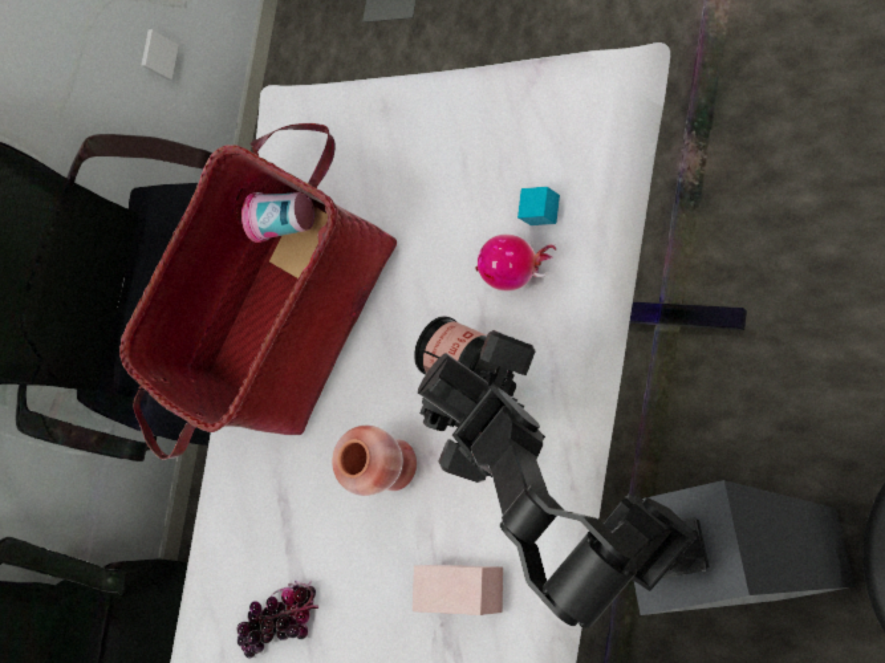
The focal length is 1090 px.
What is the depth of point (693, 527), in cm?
131.9
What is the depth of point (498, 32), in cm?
248.0
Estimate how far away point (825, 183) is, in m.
2.08
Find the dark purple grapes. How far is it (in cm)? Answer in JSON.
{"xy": [267, 619], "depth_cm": 156.0}
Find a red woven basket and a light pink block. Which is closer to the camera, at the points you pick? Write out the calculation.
Red woven basket: at (193, 352), depth ≈ 169.5 cm
Light pink block: at (441, 592), depth ≈ 141.8 cm
Comparison: 141.8 < 169.5
Closer to the camera: light pink block
